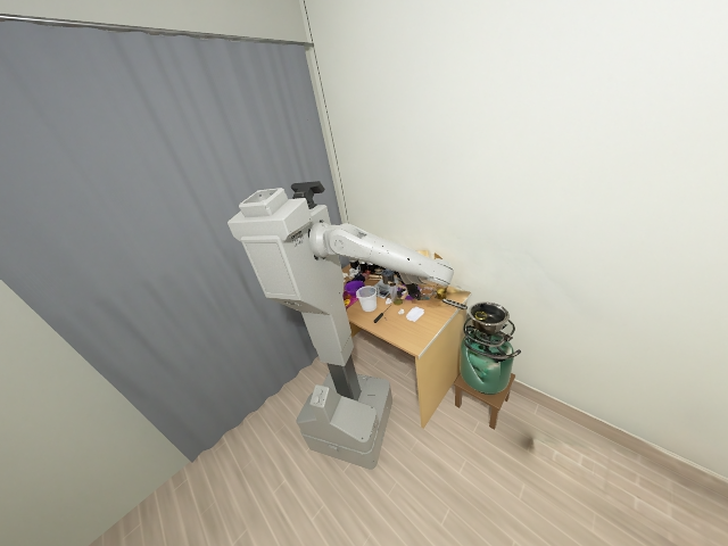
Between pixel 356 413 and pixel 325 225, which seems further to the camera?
pixel 356 413

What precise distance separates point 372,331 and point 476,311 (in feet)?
2.12

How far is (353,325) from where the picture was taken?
100.78 inches

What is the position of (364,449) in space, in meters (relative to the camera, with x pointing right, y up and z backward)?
(0.003, -1.002, -1.402)

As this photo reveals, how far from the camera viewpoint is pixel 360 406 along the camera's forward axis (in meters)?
1.49

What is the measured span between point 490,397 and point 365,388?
2.686 feet

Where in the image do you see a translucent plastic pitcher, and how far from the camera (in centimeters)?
(367, 303), 164.5 centimeters

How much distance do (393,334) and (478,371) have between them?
0.55m

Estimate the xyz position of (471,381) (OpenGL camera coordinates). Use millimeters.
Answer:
(675, -682, -1553)

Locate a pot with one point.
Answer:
(487, 327)

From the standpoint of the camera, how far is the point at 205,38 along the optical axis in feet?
4.12

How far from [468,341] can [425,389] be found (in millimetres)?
403

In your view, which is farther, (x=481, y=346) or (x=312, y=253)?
(x=481, y=346)

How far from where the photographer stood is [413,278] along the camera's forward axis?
46.64 inches

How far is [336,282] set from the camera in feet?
4.20

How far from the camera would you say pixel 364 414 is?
146.8 centimetres

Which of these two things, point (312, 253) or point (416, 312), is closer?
point (312, 253)

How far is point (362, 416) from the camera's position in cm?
145.4

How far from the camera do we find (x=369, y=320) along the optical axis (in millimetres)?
1620

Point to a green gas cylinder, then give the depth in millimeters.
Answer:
(479, 371), 1463 millimeters
